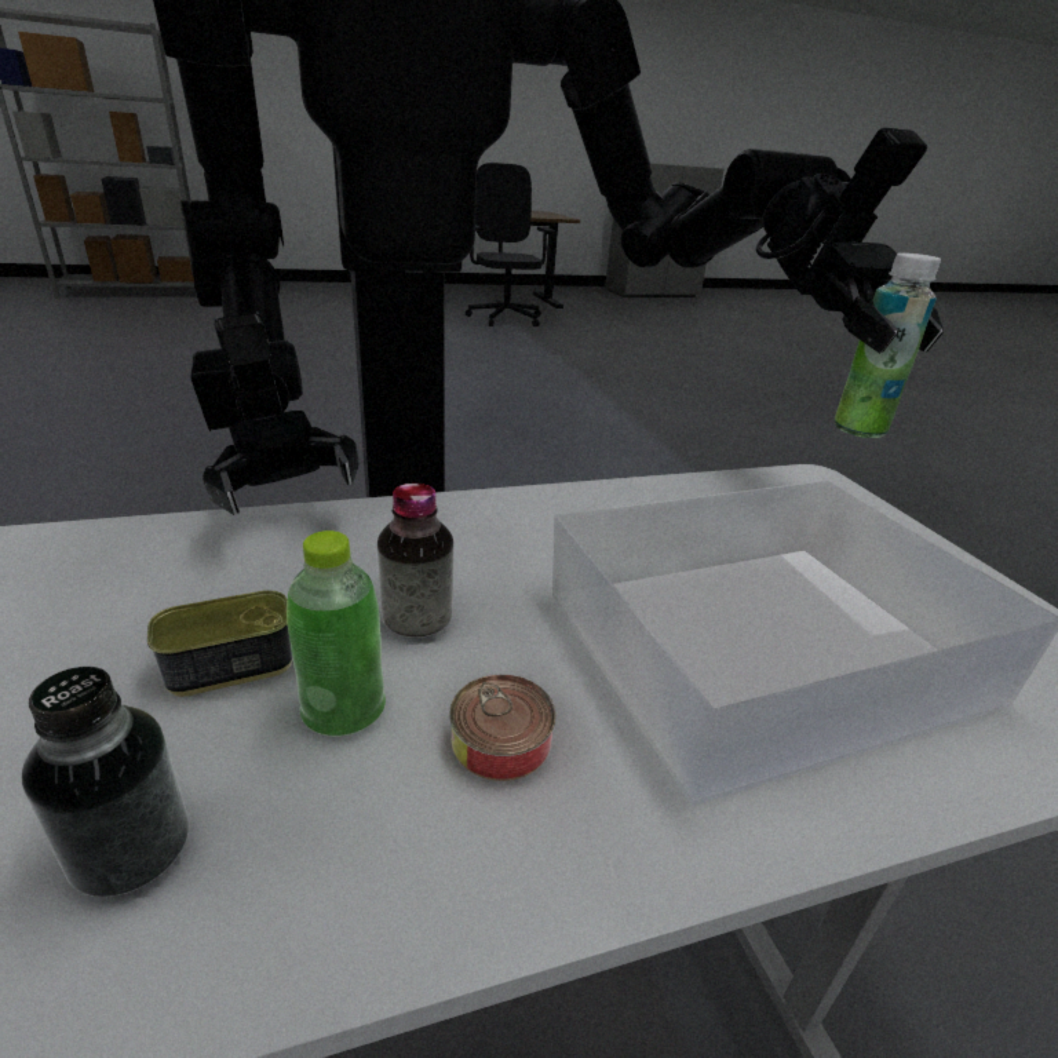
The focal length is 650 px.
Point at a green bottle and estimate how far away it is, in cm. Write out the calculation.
Location: (353, 652)
Opposite edges: (292, 653), (381, 642)
Apparent span = √((381 - 292)² + (653 - 642)²) = 90 px
Real span ≈ 6.1 cm
Depth = focal length × real span / apparent span = 650 × 6.1 / 90 = 44.1 cm
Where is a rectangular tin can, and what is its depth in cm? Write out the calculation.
Location: (222, 659)
Opposite edges: (213, 599), (228, 685)
Apparent span = √((228 - 213)² + (685 - 599)²) = 87 px
Real span ≈ 7.2 cm
Depth = focal length × real span / apparent span = 650 × 7.2 / 87 = 53.8 cm
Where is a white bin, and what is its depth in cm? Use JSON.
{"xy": [718, 644], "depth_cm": 60.5}
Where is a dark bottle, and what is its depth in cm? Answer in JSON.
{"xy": [115, 792], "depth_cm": 33.8}
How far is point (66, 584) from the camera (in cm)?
62.5
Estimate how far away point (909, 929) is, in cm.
118.3
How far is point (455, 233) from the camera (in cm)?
90.2
